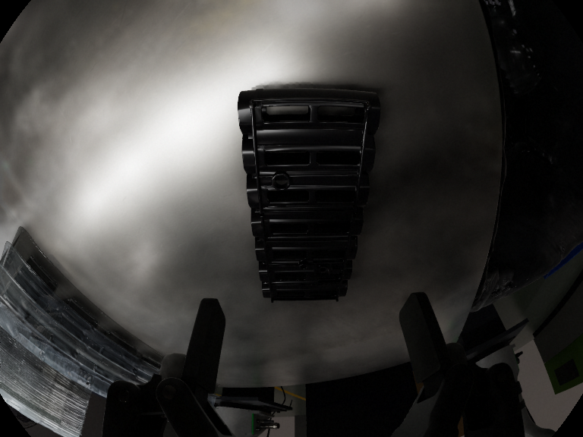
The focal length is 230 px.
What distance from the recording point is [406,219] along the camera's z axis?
156 millimetres

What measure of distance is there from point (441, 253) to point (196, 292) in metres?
0.233

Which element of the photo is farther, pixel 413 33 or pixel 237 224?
pixel 237 224

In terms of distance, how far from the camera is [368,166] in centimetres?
11.0

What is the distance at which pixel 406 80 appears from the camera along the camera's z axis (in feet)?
0.331

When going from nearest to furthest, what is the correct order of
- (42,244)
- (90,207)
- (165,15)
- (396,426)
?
(165,15)
(90,207)
(42,244)
(396,426)

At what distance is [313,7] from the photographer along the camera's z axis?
81mm

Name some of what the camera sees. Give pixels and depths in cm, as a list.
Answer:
- clear plastic tray (83, 374): 18.5 cm

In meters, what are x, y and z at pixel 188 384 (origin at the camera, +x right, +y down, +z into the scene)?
(-0.036, 0.058, 0.062)

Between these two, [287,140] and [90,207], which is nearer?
[287,140]

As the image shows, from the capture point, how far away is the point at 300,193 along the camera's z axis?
13.8 centimetres

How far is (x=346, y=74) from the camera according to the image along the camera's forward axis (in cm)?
10.2

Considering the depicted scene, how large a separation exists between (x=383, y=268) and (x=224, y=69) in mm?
185

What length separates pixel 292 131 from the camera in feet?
0.331

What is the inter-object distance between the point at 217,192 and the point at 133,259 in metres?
0.123

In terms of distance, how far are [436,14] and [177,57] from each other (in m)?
0.142

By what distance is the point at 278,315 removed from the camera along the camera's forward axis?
0.230 metres

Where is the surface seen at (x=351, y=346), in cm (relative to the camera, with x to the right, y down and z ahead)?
(8.4, 17.8, 28.5)
